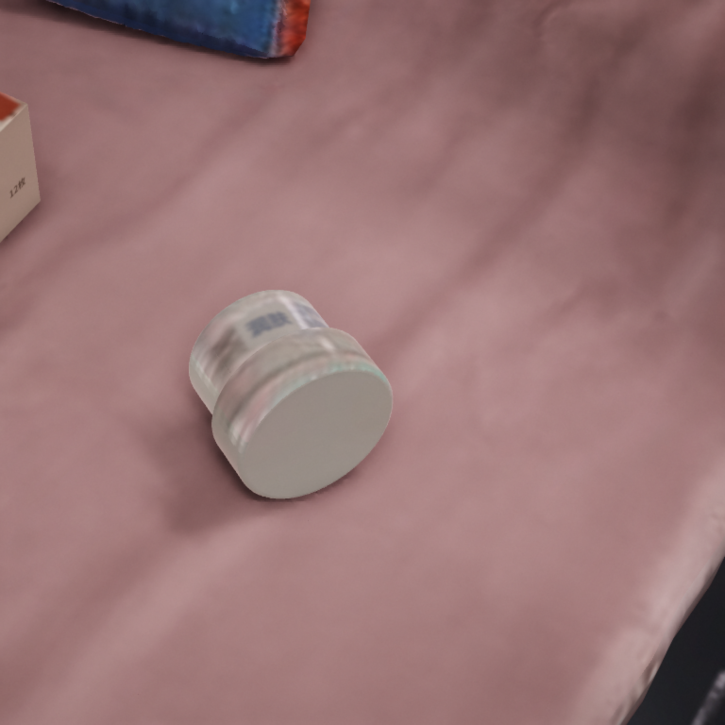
- Distance of the spot at pixel <437, 306> relative to the spot at pixel <0, 241>?
A: 552 mm B: 297 mm C: 160 mm
- C: 160 mm
- depth of the spot at pixel <42, 324>
A: 1979 mm B: 1038 mm C: 545 mm
- C: 545 mm
- Which of the spot at pixel <476, 181> and the spot at pixel <241, 497> is at the front, depth-wise?
A: the spot at pixel <476, 181> B: the spot at pixel <241, 497>
- B: the spot at pixel <241, 497>
- I want to know how far the spot at pixel <501, 445> is from the camera.
A: 1120 mm B: 526 mm C: 248 mm D: 2382 mm
- B: 526 mm
